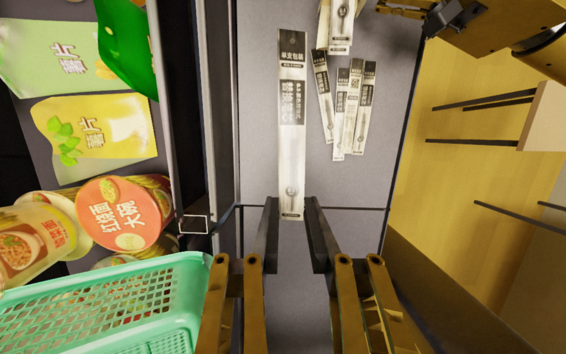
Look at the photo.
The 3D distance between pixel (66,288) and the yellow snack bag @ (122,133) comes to 259 mm.
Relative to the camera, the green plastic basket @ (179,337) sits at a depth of 225 mm.
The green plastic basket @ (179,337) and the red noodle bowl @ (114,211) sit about 222 mm from each other.
